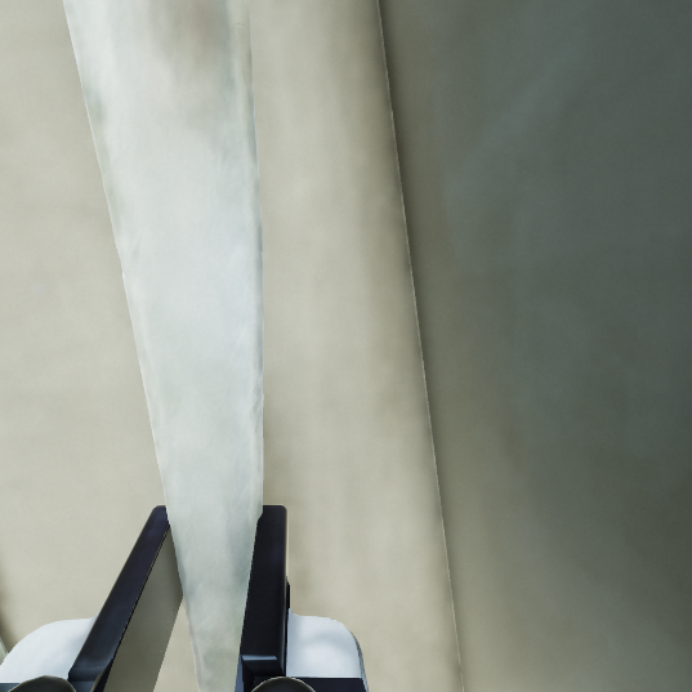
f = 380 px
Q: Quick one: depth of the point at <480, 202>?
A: 92mm
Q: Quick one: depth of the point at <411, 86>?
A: 108mm
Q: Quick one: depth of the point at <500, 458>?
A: 108mm
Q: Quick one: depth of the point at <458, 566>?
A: 161mm
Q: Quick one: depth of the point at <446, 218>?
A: 106mm
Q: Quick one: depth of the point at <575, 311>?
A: 73mm
